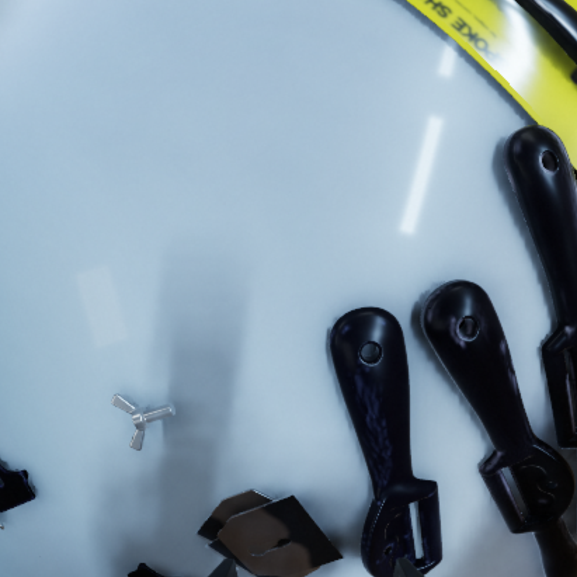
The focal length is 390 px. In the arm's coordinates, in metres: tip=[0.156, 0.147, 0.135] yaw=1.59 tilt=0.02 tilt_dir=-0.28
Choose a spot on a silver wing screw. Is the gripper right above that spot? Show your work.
Silver wing screw: at (136, 441)
Spot straight below the gripper: (315, 497)
Gap right in the picture ≈ -0.069 m
Gap up in the picture ≈ 0.027 m
Picture right, in the arm's axes = (cos(yaw), sin(yaw)) = (cos(1.59), sin(1.59)) = (-0.019, 1.000)
Picture up, in the arm's axes = (-sin(yaw), cos(yaw)) = (-1.000, -0.019)
Move = gap right * picture right + gap up * picture up = -0.069 * (-0.019, 1.000) + 0.027 * (-1.000, -0.019) = (-0.026, -0.070) m
Target = tip + move = (0.156, 0.147) + (-0.026, -0.070) = (0.130, 0.077) m
Distance to move = sqrt((-0.026)^2 + (-0.070)^2) = 0.075 m
Lined up (within 0.02 m)? 0.075 >= 0.02, so no
